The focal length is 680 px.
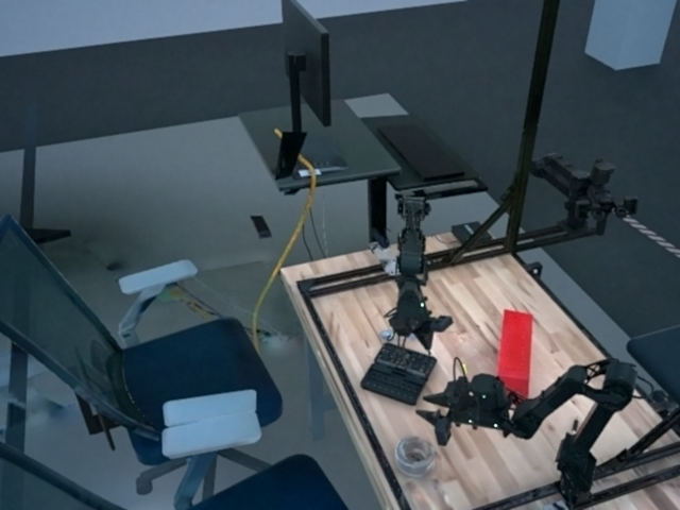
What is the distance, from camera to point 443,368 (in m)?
1.905

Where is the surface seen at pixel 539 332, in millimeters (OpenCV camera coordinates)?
(590, 228, 2018)

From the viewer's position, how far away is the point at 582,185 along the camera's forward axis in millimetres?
2267

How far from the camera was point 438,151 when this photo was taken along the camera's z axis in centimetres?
272.0

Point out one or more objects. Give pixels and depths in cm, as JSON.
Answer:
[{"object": "clear round cylinder", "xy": [428, 453], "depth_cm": 163.0}, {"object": "black tool case", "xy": [406, 387], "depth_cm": 183.7}]

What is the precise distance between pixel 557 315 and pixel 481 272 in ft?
0.946

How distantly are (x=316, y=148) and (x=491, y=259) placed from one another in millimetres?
790

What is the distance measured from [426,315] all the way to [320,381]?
877 mm

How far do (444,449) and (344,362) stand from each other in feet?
1.272

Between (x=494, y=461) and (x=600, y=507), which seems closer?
(x=600, y=507)

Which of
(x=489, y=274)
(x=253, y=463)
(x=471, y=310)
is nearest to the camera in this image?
(x=471, y=310)

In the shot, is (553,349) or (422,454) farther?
(553,349)

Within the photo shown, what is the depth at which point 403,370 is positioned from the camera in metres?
1.874

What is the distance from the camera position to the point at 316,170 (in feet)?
8.043

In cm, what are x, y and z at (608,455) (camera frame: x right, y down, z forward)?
(65.6, 49.0, 166.5)

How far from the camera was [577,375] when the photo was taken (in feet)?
4.440

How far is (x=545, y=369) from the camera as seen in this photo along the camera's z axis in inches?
74.69

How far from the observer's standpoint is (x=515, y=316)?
6.307ft
